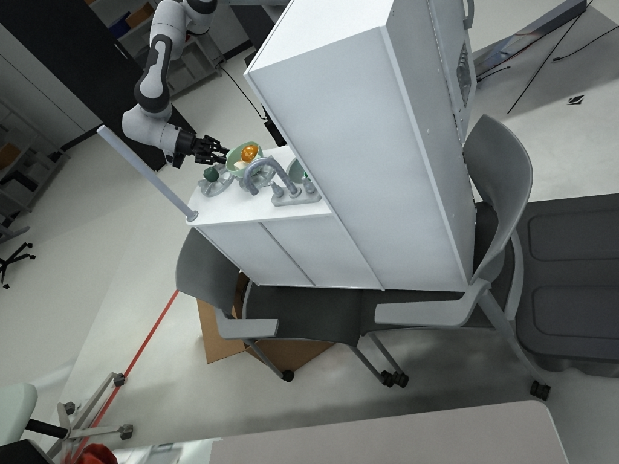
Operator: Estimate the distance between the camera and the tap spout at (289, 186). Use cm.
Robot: 95.9
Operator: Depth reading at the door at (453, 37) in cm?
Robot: 85.7
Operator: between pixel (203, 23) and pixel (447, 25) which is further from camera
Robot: pixel (203, 23)
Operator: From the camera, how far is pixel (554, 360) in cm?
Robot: 112.1
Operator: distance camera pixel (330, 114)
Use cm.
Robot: 66.6
